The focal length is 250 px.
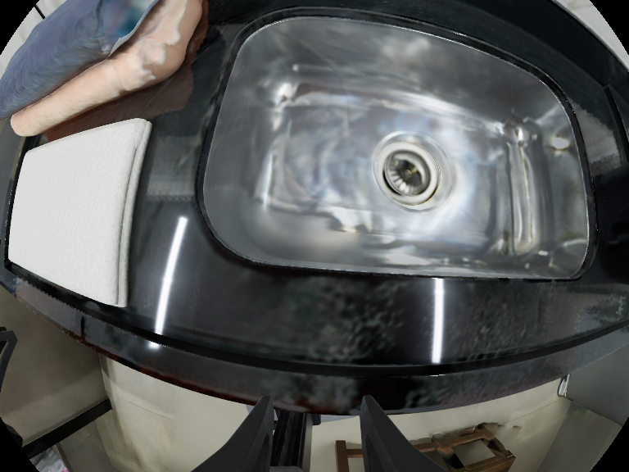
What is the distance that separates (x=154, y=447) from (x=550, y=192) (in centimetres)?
222.4

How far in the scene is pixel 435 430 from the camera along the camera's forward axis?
38.35 inches

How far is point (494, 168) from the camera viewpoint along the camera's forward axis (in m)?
0.368

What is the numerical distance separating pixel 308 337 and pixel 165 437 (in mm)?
1693

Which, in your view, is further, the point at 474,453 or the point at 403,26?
the point at 474,453

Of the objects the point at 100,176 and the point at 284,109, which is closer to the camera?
the point at 100,176

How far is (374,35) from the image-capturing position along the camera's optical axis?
271 mm

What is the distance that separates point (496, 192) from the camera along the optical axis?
0.364 meters

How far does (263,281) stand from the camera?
0.668 ft

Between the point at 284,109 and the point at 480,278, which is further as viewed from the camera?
the point at 284,109

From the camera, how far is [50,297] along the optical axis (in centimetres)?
18.8

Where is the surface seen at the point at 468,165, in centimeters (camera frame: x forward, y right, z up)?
(37.3, 27.2, 12.6)

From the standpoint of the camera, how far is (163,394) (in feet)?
3.381

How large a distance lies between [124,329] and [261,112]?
0.356 meters

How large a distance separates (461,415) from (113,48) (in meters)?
1.797

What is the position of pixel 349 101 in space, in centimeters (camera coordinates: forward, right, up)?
(38.2, 6.0, 23.0)

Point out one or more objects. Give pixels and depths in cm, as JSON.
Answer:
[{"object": "white towel", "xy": [76, 204], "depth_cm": 19.3}]

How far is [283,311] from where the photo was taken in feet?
0.659
